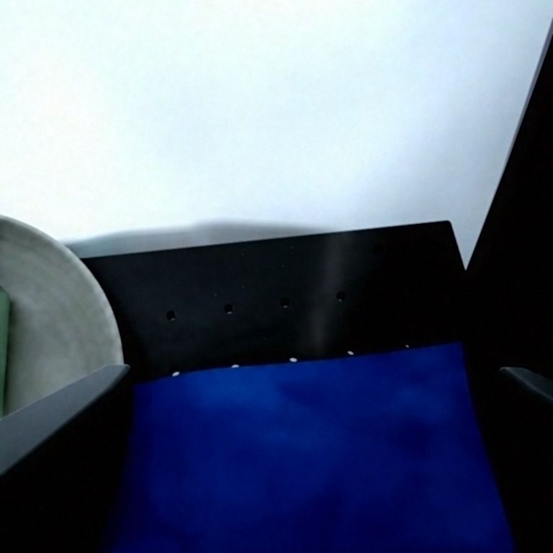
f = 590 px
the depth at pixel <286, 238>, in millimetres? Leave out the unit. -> 329
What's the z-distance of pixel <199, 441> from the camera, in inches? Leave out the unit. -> 10.9
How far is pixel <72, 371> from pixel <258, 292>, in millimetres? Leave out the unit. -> 101
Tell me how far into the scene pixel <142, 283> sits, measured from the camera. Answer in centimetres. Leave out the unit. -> 31.5
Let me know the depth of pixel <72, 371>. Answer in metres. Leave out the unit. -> 0.288
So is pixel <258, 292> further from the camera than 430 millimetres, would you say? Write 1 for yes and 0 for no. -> 0
